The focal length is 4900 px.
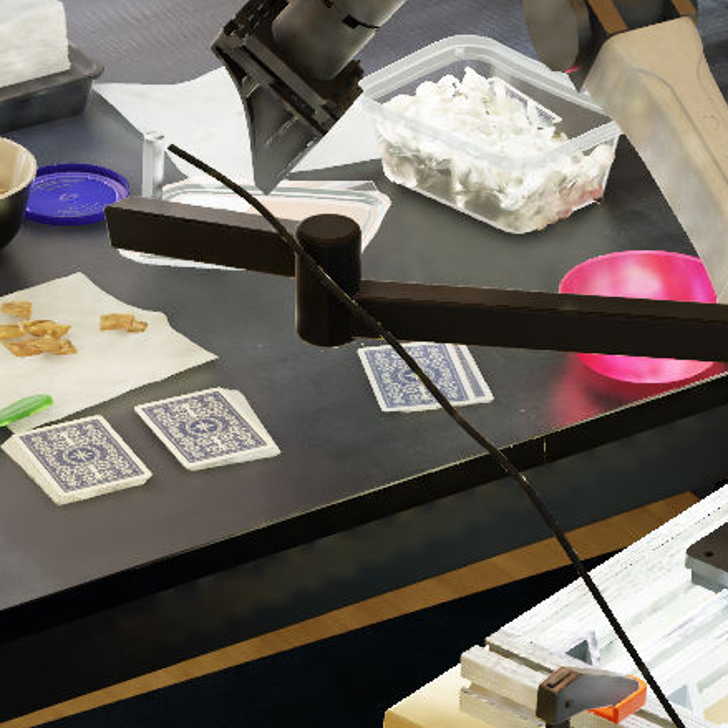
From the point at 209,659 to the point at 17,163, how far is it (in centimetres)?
100.9

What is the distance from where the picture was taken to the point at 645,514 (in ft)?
14.91

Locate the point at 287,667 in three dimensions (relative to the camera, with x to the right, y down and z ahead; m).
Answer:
(-0.055, 0.217, 3.498)

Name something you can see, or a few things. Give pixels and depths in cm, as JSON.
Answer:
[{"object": "transparent container", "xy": [543, 186], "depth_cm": 340.8}]

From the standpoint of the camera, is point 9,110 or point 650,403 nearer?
point 650,403

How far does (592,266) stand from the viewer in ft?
10.80

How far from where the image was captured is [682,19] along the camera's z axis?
305.0 centimetres

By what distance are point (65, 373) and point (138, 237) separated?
2.163 feet

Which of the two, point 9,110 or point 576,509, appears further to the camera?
point 9,110

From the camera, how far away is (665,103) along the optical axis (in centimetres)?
301.2

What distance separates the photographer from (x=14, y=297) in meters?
3.34

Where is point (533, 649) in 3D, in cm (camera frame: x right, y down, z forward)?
(10.0, 16.9, 289.9)

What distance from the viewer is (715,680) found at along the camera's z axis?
2.91 meters

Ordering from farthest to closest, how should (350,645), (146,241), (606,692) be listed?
(350,645)
(606,692)
(146,241)

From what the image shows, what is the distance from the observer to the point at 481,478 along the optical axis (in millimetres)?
3166

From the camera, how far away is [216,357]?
325.6 centimetres

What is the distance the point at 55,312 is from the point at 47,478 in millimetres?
229

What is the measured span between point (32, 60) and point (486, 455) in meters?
0.59
